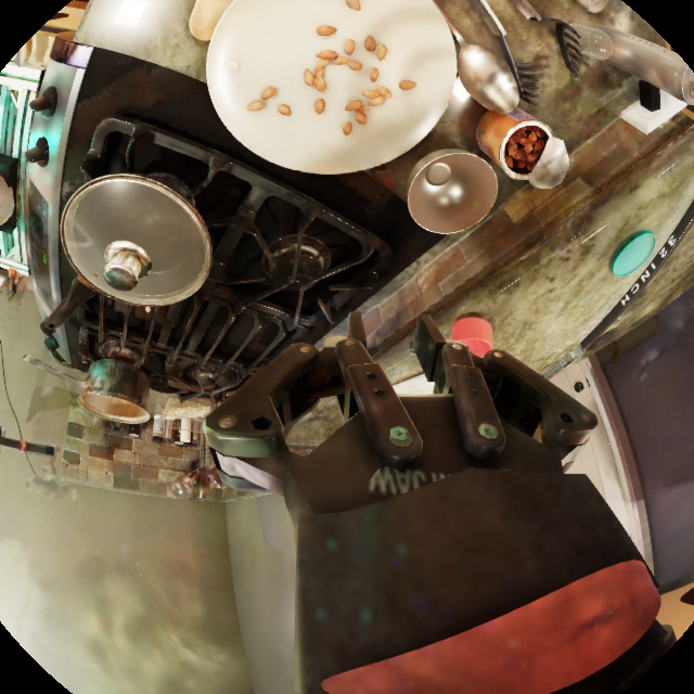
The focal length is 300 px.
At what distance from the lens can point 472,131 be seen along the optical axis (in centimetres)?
30.0

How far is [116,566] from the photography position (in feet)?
2.017

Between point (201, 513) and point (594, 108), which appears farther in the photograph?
point (201, 513)

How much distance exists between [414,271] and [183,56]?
0.481 meters

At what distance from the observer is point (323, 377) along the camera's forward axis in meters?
0.121

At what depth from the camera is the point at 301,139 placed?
0.951 ft

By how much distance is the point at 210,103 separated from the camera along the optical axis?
235 millimetres

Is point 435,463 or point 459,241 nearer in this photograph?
point 435,463

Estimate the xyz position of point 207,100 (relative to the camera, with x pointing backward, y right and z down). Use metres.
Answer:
(-0.230, -0.152, -0.268)

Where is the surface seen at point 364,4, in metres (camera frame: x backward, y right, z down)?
(-0.159, 0.017, -0.330)

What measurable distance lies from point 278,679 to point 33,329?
1516 mm

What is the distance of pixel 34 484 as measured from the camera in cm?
54.6

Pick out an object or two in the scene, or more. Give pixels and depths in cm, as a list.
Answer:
- grate (158, 136): 23.0 cm
- metal spoon (488, 82): 23.2 cm
- green coaster (628, 259): 28.2 cm
- steel saucepan (117, 385): 49.4 cm
- beige plate (274, 35): 17.9 cm

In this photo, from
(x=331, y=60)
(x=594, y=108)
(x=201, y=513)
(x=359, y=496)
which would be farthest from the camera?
(x=201, y=513)

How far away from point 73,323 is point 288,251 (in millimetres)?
522

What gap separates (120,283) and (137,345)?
0.359 metres

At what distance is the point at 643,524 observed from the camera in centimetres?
85.8

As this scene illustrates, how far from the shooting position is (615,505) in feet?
3.375
